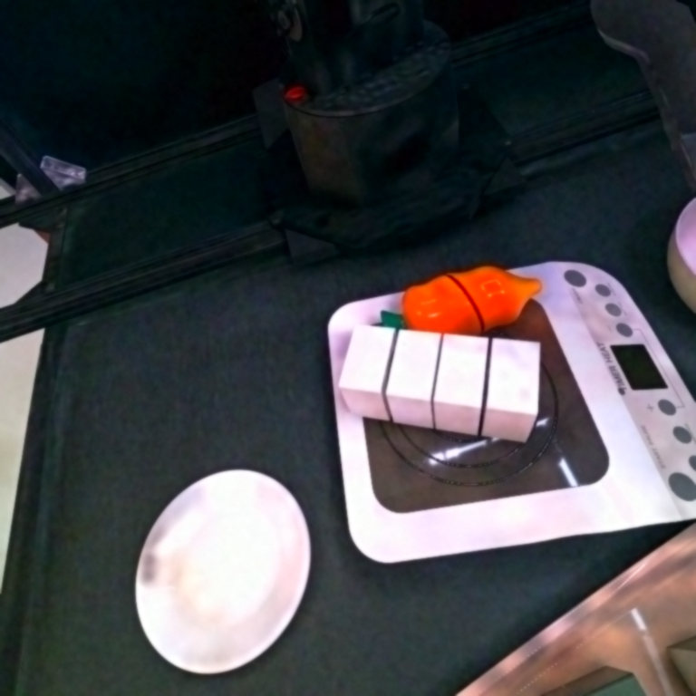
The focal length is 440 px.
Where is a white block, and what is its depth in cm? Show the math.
Position in the image: (515, 363)
Edge pixels: (507, 439), (516, 339)
Size in the image = sqrt((516 - 507)^2 + (439 - 339)^2) = 100 px
Physical size: about 4.9 cm
Depth = focal length * physical size / size in the image = 440 * 4.9 / 100 = 21.6 cm
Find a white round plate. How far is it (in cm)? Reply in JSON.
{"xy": [226, 551], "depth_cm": 25.2}
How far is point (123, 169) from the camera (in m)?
0.459
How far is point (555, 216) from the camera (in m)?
0.336
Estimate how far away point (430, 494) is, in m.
0.216
